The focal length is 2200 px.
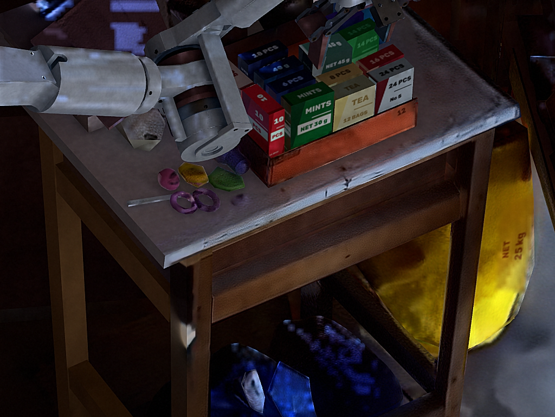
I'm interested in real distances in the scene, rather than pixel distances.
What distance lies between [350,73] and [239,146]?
6.01 inches

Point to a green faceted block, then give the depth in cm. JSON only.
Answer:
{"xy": [221, 175], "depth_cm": 248.6}

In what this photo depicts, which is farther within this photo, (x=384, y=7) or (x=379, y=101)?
(x=379, y=101)

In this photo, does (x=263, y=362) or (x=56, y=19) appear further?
(x=263, y=362)

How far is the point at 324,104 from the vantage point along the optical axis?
2465 millimetres

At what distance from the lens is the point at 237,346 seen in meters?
2.922

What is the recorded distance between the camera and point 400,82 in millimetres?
2520

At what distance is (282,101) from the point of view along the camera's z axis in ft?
8.054

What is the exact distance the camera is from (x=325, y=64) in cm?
249.8

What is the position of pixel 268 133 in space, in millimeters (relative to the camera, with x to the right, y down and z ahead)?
(-10, -84, 2461)

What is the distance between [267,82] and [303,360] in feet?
2.022

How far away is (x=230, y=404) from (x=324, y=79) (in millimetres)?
547

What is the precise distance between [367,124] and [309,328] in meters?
0.593

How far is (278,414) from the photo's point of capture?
2868 mm

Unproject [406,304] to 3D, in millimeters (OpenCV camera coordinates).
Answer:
(192, 142, 3265)

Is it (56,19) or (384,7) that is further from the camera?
(56,19)

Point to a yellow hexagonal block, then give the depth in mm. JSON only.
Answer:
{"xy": [192, 174], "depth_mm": 2481}

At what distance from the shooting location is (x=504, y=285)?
10.929ft

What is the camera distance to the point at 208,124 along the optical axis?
2255mm
